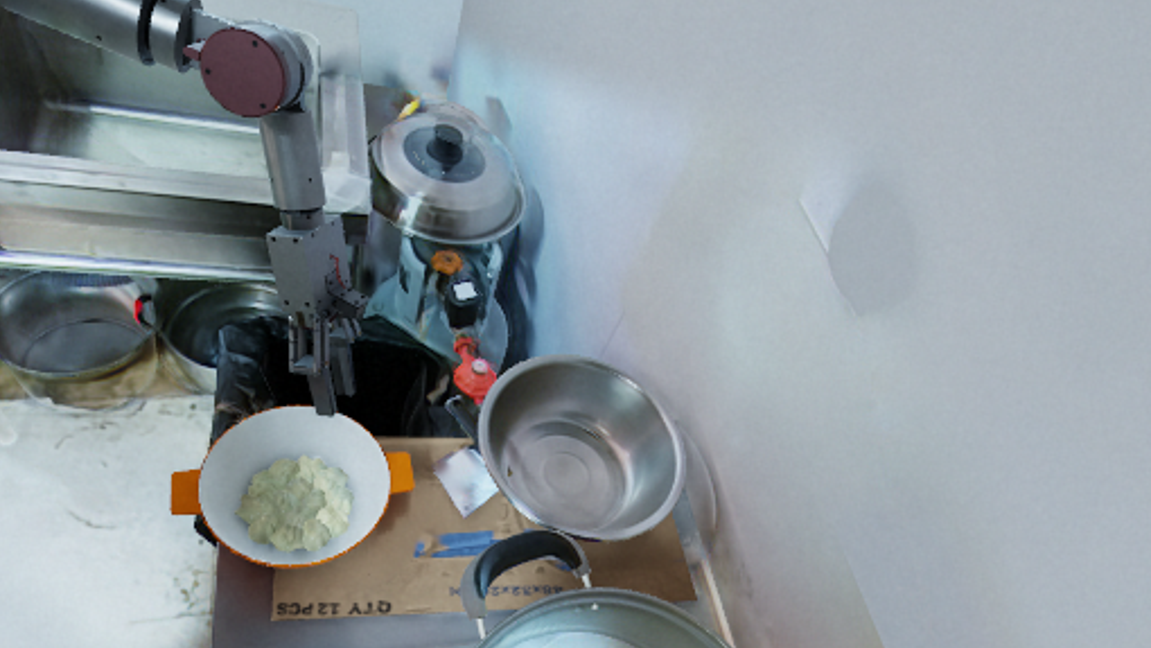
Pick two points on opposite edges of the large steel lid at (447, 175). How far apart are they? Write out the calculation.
Physical size ≈ 23.2 cm
Opposite edges: (447, 115), (447, 243)
Size in pixels = 243 − 115 = 128 px
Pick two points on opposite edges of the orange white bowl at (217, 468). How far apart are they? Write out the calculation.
Physical size ≈ 19.6 cm
Opposite edges: (219, 439), (369, 534)
Size in pixels = √((369 − 219)² + (534 − 439)²) = 178 px
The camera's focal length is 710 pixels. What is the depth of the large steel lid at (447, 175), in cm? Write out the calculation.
Distance = focal length × physical size / size in pixels = 710 × 23.2 / 128 = 128.7 cm
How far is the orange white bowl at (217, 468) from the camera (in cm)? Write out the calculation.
Distance = focal length × physical size / size in pixels = 710 × 19.6 / 178 = 78.2 cm
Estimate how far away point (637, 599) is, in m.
0.610
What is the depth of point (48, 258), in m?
1.168
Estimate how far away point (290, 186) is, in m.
0.680
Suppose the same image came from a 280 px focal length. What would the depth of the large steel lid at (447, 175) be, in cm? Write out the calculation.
Distance = focal length × physical size / size in pixels = 280 × 23.2 / 128 = 50.8 cm
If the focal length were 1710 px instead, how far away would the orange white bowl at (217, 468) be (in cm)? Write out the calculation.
Distance = focal length × physical size / size in pixels = 1710 × 19.6 / 178 = 188.3 cm
